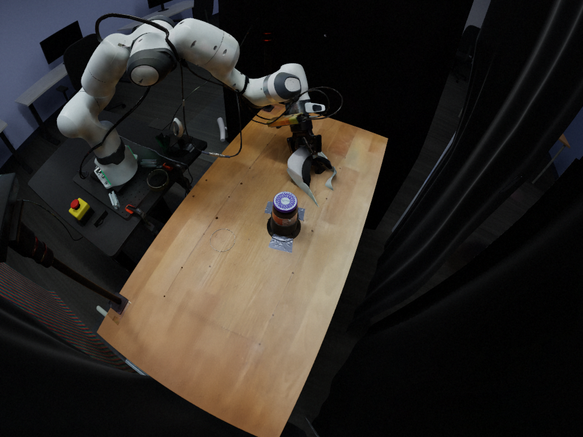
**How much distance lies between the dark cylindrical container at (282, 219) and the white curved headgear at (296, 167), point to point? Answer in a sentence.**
A straight line from the dark cylindrical container at (282, 219) to the white curved headgear at (296, 167) would be 23.3 centimeters long.

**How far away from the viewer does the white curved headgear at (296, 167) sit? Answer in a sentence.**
Looking through the camera, the white curved headgear at (296, 167) is about 87.5 centimeters away.

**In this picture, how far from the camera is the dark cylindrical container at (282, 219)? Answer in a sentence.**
The picture puts the dark cylindrical container at (282, 219) at a depth of 72.7 centimeters.

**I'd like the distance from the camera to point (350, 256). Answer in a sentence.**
From where the picture was taken, point (350, 256) is about 77.8 centimeters away.

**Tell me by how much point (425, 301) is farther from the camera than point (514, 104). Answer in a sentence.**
Relative to the camera, point (425, 301) is deeper than point (514, 104) by 42.4 centimeters.

